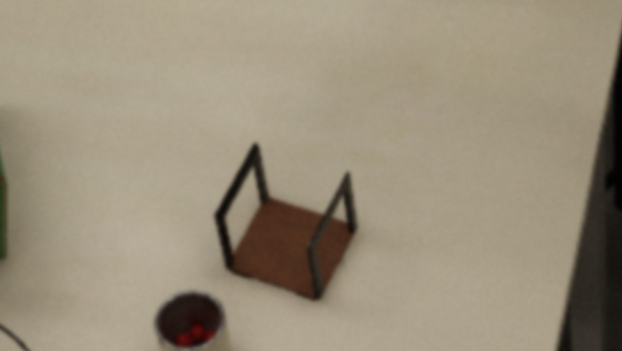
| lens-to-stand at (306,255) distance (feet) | 9.1 |
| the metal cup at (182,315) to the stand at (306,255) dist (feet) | 0.5 |
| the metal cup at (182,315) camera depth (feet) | 8.9 |
